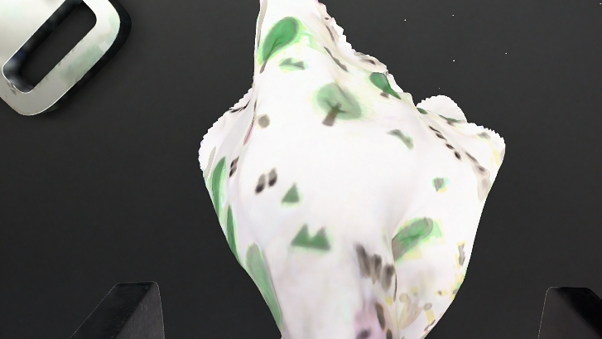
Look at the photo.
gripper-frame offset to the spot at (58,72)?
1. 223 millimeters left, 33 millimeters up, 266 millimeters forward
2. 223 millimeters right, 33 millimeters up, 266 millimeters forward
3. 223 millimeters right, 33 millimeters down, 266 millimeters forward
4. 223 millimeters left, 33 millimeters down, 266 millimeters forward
1
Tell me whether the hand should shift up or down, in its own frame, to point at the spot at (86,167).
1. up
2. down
2
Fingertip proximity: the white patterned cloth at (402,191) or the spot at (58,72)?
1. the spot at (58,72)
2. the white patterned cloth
2
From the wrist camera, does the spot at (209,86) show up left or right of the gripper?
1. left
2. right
1
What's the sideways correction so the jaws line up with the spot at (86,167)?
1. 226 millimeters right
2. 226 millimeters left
2
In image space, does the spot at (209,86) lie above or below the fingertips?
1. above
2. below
1
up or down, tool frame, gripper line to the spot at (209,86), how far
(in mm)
19 millimeters up.
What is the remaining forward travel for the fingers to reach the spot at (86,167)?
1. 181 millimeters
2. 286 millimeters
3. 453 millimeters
2
